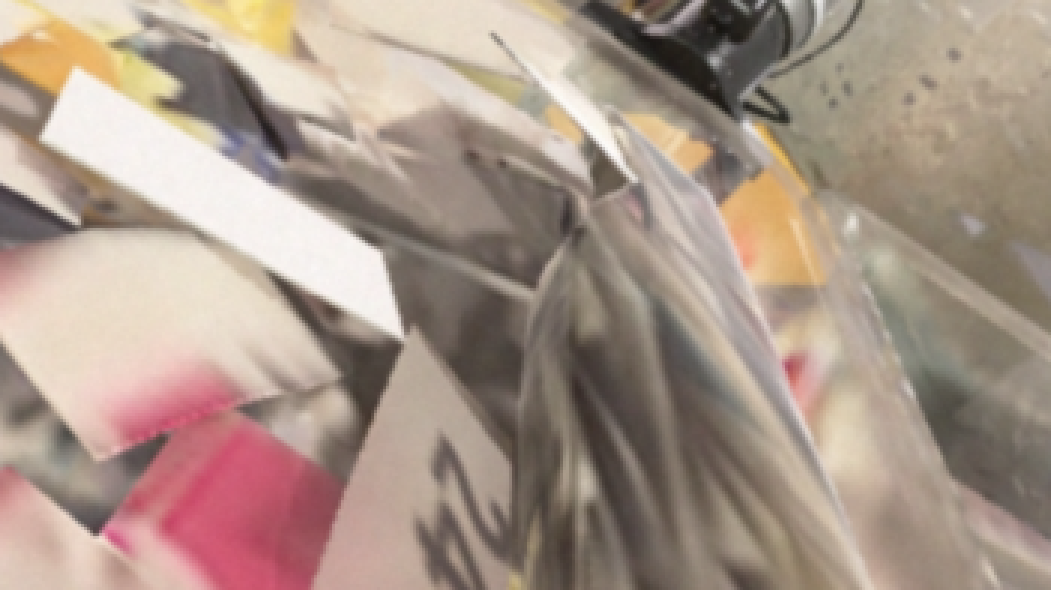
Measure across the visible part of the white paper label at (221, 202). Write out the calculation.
Physical size ≈ 4.6 cm
Opposite edges: (57, 103), (397, 309)
Apparent size = √((397 − 57)² + (309 − 103)²) = 398 px
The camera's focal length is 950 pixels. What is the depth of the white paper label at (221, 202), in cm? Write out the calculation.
Depth = focal length × physical size ÷ apparent size = 950 × 4.6 ÷ 398 = 11.0 cm
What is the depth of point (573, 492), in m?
0.09
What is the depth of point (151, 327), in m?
0.08
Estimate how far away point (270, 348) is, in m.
0.10
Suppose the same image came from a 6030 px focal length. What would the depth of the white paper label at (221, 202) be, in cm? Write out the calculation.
Depth = focal length × physical size ÷ apparent size = 6030 × 4.6 ÷ 398 = 69.7 cm
